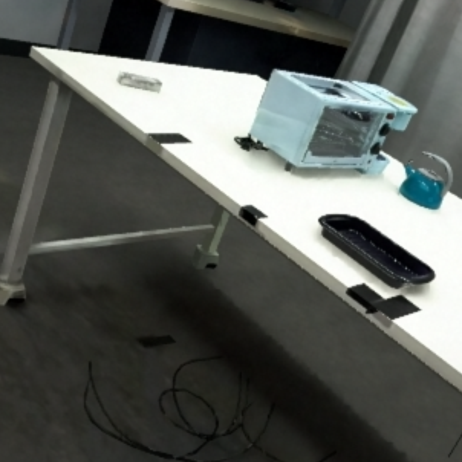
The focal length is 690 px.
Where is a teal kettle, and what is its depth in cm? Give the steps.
Pixel: (421, 191)
Edges: (405, 169), (448, 190)
Apparent span = sqrt((448 - 405)^2 + (190 - 169)^2) = 48 px
Physical span ≈ 13.5 cm
Distance = focal length * physical span / apparent span = 690 * 13.5 / 48 = 194.1 cm
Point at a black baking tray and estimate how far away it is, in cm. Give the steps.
Pixel: (381, 250)
Edges: (324, 215), (420, 284)
Apparent span = sqrt((420 - 324)^2 + (284 - 215)^2) = 118 px
Physical span ≈ 24.5 cm
Distance = focal length * physical span / apparent span = 690 * 24.5 / 118 = 143.3 cm
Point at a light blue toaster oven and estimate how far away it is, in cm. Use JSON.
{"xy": [292, 100], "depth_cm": 165.2}
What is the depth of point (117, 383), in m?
1.93
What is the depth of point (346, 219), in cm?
147.1
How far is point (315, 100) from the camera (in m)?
1.61
